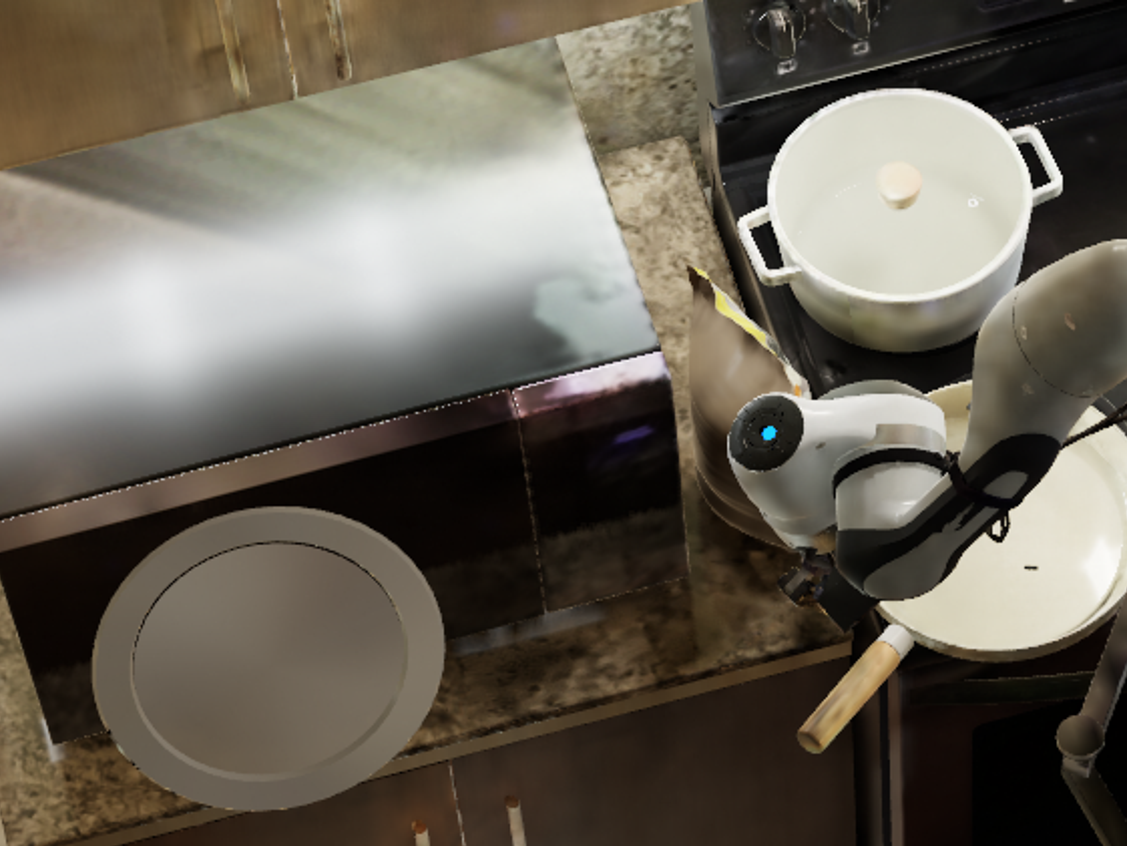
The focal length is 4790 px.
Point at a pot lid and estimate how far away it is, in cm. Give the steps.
Position in the image: (872, 234)
Opposite edges: (767, 195), (1030, 195)
Size in the image = 1030 − 767 = 263 px
Physical size ≈ 24.7 cm
Distance = focal length × physical size ÷ size in the image = 4790 × 24.7 ÷ 263 = 449.9 cm
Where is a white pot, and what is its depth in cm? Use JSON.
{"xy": [937, 316], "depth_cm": 447.2}
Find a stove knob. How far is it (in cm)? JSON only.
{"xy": [780, 15], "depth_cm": 447.1}
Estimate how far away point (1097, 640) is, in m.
4.448
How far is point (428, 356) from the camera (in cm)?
422.2
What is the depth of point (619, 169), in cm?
476.0
